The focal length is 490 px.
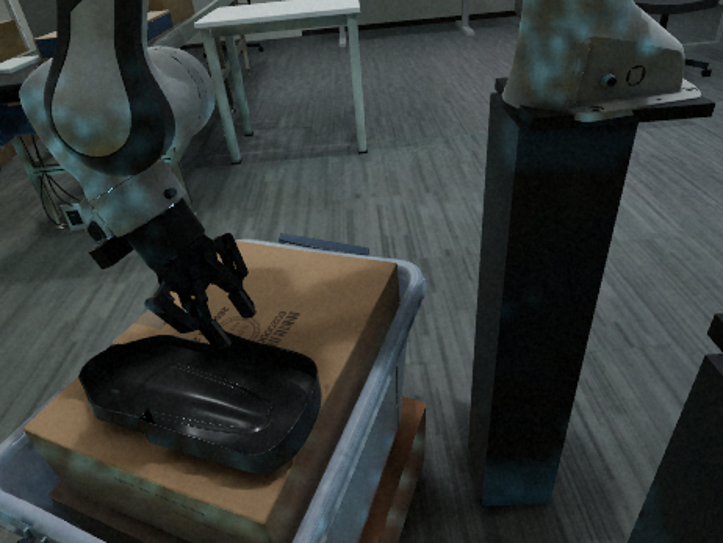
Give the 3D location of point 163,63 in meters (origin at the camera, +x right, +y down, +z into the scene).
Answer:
(-0.176, -0.185, 0.409)

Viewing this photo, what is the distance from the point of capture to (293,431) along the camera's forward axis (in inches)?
19.87

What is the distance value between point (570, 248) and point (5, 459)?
31.36 inches

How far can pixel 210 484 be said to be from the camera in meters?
0.511

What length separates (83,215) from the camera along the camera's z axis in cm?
210.6

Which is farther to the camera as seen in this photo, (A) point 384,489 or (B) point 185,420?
(A) point 384,489

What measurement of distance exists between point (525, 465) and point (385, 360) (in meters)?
0.474

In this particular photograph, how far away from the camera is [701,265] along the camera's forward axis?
64.68 inches

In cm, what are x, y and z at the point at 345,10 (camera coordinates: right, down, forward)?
(-7.8, -120.1, 211.5)

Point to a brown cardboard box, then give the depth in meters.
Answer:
[398, 474], 0.941 meters

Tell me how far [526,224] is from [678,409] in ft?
2.868

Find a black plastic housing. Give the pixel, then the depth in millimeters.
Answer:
(232, 407), 578 millimeters

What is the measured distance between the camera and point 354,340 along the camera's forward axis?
65.5 cm

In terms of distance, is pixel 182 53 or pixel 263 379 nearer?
pixel 182 53

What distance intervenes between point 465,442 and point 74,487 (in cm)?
83.2

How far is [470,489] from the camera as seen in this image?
110.9 cm

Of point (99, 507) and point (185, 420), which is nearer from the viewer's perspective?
point (185, 420)

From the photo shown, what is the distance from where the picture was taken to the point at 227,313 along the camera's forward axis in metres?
0.722

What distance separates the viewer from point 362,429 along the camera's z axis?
62.1cm
